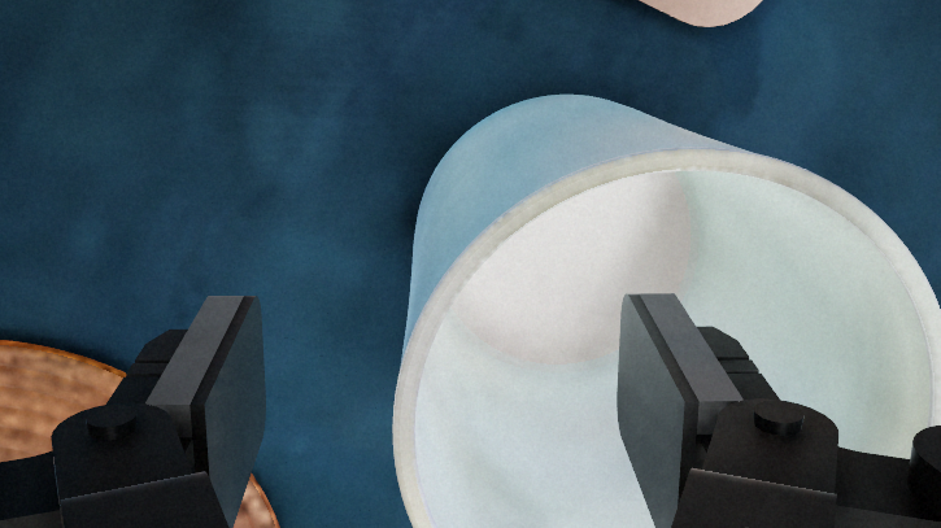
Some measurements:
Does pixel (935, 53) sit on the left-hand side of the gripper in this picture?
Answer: No
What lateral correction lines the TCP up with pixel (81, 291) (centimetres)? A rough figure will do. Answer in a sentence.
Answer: The lateral shift required before the jaws line up with pixel (81, 291) is 8 centimetres left.
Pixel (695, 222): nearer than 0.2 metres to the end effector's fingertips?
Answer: Yes
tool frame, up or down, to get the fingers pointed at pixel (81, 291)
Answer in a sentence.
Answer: For pointing at pixel (81, 291), the required vertical shift in the tool frame is down.
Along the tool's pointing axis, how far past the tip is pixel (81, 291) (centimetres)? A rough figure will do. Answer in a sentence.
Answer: Ignoring sideways offset, pixel (81, 291) is ahead of the fingertips along the approach axis by 9 centimetres.
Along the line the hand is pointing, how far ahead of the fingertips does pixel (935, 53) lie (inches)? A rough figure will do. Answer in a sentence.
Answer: In the pointing direction, the distance still to close between the jaws and pixel (935, 53) is 4 inches.
